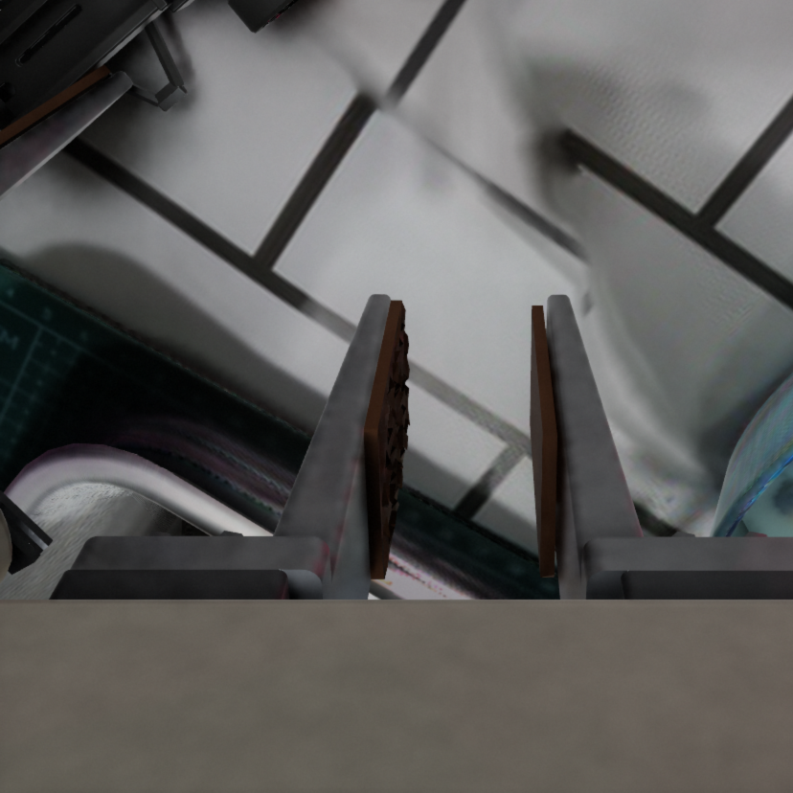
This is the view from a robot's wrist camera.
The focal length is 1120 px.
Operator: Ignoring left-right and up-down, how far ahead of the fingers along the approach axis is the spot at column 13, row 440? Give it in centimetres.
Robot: 7.1
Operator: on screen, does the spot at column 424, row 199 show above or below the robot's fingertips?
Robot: above
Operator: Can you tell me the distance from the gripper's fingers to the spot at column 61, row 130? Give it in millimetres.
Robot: 93
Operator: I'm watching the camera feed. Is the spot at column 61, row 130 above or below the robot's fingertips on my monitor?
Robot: above
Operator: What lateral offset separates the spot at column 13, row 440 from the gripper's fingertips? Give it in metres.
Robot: left 0.121
